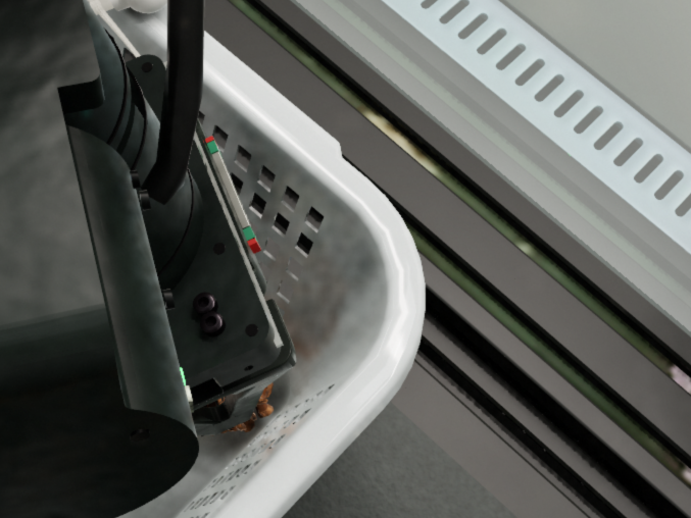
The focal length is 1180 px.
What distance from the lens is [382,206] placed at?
35.7 centimetres

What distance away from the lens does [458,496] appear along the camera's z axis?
430 mm

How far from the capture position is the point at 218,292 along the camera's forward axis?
0.304 m

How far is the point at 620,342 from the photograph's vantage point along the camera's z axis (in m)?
0.460

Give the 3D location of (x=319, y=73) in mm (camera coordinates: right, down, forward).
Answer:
(-11, -79, 507)

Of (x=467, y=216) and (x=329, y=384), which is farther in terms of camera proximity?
(x=467, y=216)

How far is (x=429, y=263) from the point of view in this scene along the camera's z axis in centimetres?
46.7

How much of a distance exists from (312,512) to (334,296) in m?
0.088

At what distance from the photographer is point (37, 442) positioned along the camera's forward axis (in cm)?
18.7

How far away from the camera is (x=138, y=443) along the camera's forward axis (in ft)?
0.651

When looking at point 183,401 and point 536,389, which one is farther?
point 536,389

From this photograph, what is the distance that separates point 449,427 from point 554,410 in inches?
1.62

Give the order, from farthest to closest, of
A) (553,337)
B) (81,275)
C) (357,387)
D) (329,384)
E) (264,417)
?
(553,337)
(264,417)
(329,384)
(357,387)
(81,275)

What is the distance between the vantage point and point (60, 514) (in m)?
0.216

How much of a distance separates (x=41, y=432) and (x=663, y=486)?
308mm

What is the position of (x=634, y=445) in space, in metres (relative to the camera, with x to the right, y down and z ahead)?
(0.109, 0.070, 0.443)

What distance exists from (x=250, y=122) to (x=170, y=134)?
157 mm

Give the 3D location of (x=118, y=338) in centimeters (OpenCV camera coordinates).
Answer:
(-3.7, 1.3, 19.3)

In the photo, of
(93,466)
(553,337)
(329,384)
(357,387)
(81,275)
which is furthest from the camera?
(553,337)

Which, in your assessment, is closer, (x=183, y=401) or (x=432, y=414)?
(x=183, y=401)

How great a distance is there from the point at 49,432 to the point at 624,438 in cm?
30.3

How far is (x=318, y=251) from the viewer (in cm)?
38.0
